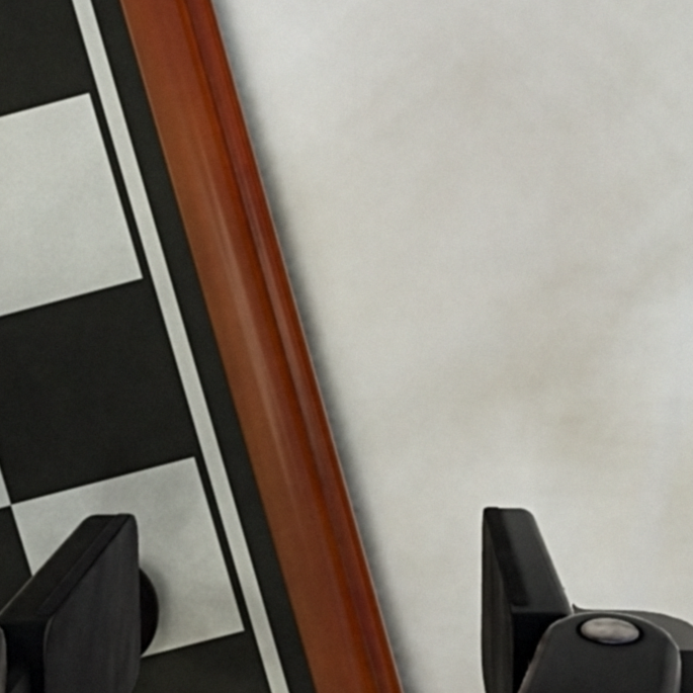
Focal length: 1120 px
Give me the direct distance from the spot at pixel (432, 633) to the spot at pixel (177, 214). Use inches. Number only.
4.4
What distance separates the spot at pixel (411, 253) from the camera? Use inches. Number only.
9.7
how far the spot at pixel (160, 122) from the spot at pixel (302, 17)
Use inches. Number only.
1.5
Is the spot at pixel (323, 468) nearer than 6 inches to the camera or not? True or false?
False
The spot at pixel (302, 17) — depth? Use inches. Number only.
9.4
